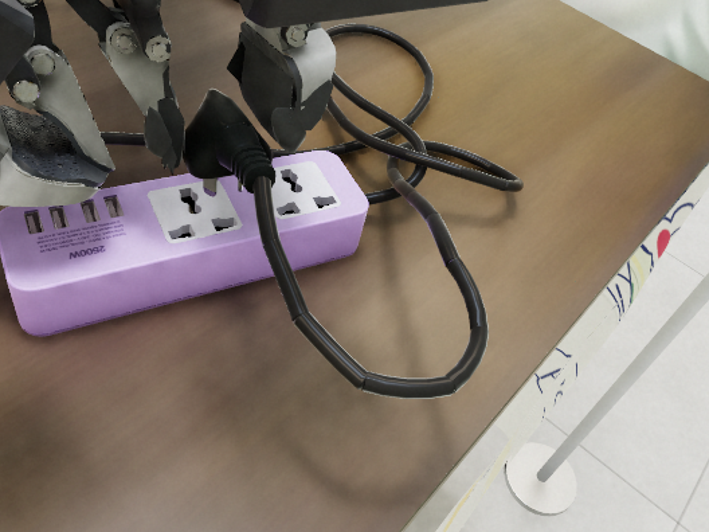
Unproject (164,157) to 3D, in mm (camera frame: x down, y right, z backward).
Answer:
(-41, -71, -256)

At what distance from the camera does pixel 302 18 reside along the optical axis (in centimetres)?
14.8

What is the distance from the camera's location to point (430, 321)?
12.95 inches

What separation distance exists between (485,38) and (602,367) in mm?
925

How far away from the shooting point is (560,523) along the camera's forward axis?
1068mm

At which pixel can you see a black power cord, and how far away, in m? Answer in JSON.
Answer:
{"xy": [418, 157], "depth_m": 0.352}

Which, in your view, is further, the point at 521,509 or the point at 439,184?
the point at 521,509

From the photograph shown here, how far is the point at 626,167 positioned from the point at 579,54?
0.455ft

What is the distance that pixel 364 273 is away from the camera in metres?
0.34

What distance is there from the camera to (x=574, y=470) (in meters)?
1.13

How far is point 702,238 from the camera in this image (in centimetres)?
160.1

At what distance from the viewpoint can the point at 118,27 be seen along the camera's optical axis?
22.5 cm

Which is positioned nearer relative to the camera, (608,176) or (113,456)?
(113,456)

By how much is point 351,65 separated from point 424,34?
0.08 meters

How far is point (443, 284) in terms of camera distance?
13.64 inches

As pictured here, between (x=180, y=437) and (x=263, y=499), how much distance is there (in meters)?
0.04

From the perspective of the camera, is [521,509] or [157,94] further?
[521,509]

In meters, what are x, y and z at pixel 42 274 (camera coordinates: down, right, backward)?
(0.003, -0.121, -0.269)
